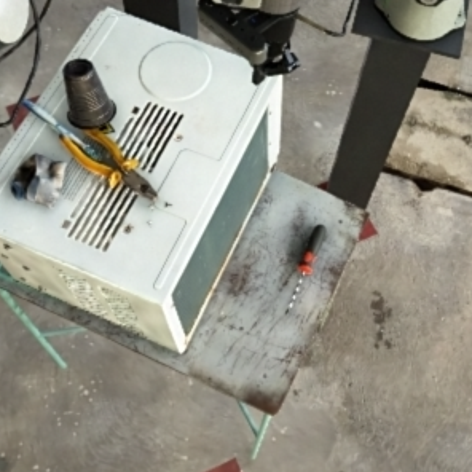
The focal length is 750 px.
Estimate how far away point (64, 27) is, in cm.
263.1
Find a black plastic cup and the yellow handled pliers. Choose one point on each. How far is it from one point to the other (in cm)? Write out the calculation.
Black plastic cup: pixel (82, 78), depth ≈ 113.5 cm
Yellow handled pliers: pixel (147, 192), depth ≈ 116.1 cm
Gap in the image plane ≈ 19.6 cm
Depth gap = 116.1 − 113.5 = 2.6 cm
Distance = √(gap in the image plane² + depth gap²) = √(19.6² + 2.6²) = 19.8 cm
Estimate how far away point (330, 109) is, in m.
2.609
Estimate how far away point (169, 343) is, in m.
1.332
